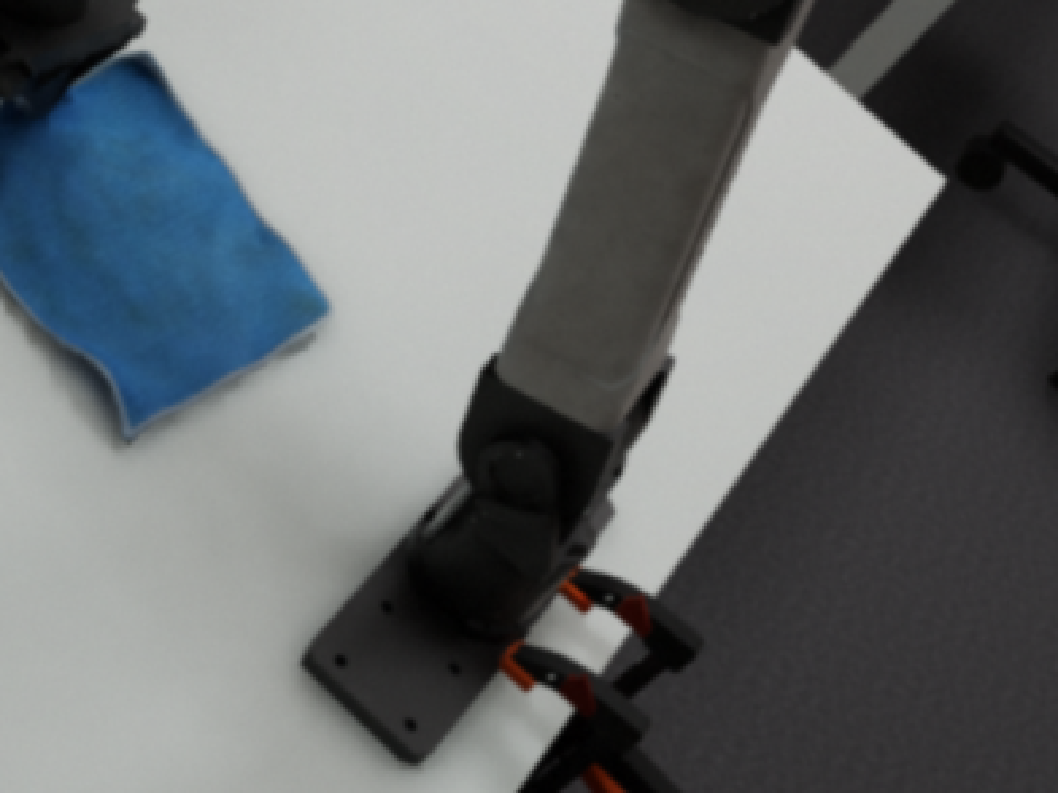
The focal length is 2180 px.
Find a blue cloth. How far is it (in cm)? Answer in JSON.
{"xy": [130, 298], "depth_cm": 100.8}
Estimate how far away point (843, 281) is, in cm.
128.0
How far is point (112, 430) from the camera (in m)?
0.964
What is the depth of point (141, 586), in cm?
92.3
